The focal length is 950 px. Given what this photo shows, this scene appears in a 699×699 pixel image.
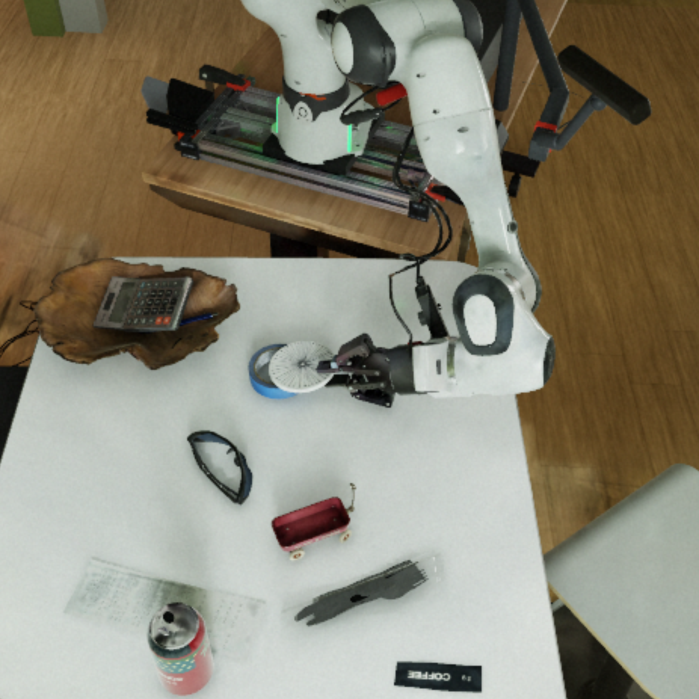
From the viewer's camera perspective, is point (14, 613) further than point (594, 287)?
No

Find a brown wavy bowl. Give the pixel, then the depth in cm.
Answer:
(64, 317), 156.0 cm

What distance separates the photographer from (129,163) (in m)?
3.05

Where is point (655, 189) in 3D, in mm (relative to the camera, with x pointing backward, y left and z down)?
(-3041, -999, -522)

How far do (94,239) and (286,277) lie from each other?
130.9cm

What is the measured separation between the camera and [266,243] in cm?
281.3

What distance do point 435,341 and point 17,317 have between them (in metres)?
1.59

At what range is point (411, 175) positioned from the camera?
1.82 meters

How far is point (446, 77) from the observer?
1222 mm

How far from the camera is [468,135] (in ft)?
4.04

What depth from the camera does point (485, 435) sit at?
1434mm

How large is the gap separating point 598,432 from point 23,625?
1.54 m

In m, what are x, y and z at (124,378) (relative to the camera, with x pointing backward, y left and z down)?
(-1.514, 0.348, 0.044)

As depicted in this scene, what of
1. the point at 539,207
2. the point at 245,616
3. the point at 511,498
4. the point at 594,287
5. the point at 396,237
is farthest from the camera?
the point at 539,207

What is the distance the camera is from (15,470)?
139.6 cm

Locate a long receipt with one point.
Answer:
(237,630)

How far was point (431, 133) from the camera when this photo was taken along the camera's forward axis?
49.03 inches

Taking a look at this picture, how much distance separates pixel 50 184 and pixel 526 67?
5.122 feet

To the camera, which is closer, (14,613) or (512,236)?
(14,613)
